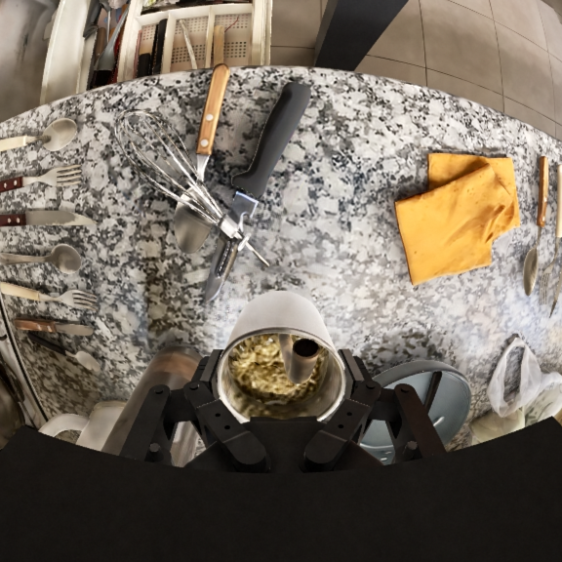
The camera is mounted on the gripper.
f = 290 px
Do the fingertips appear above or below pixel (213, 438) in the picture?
above
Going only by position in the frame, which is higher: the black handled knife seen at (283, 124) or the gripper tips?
the black handled knife seen at (283, 124)
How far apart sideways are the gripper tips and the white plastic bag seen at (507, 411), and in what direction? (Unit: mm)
right by 349 mm
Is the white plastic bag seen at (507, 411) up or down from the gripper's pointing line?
down
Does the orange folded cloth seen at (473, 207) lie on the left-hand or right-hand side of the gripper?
right
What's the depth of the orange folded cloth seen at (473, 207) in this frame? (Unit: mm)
235 mm
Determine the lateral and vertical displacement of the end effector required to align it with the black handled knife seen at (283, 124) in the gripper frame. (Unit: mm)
right by 3 mm; up by 164 mm
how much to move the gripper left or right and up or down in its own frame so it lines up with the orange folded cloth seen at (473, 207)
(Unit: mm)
right by 193 mm; up by 105 mm
